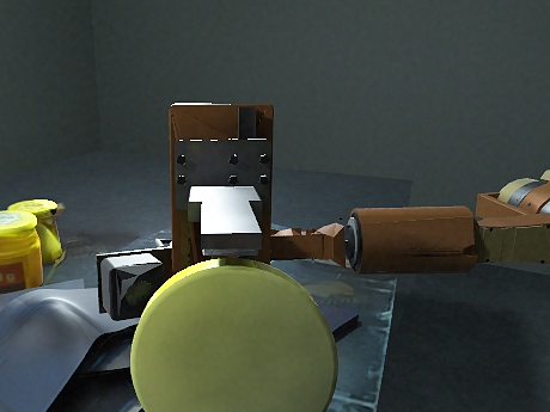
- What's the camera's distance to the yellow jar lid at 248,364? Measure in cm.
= 12.8
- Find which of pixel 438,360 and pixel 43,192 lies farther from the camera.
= pixel 438,360
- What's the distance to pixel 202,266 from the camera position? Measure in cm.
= 12.7
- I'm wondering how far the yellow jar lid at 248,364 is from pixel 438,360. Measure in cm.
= 181.8
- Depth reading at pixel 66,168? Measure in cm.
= 124.7
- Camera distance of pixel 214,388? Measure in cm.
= 12.8
